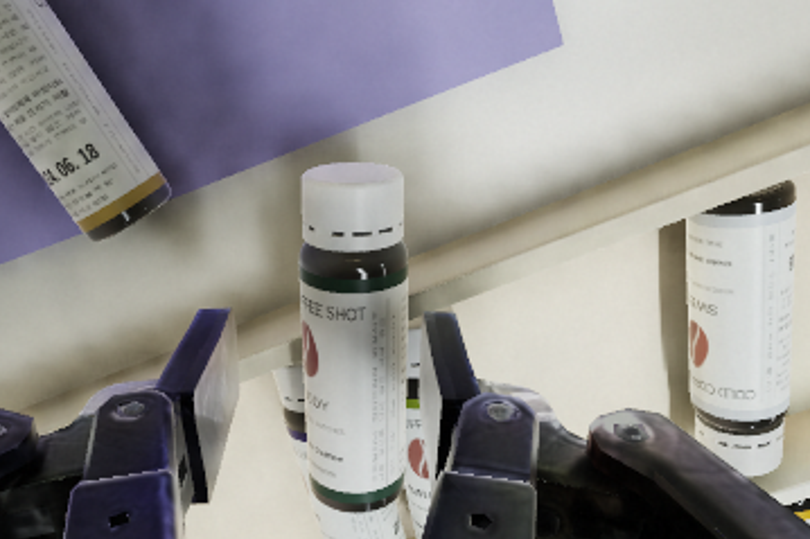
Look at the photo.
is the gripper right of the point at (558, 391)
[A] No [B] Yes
A
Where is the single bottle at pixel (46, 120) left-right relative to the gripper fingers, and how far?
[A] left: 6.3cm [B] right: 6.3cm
A
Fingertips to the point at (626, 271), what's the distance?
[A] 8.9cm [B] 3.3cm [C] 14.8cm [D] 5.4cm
A
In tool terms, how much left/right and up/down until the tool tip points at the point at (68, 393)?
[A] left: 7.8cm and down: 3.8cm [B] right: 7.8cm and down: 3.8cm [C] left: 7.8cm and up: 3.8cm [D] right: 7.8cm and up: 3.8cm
A
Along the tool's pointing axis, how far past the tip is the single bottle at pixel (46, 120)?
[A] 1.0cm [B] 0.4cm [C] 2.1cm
C
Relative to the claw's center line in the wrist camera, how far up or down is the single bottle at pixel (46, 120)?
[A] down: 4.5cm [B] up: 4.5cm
B
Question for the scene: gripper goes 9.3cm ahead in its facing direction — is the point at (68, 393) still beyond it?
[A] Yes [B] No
B
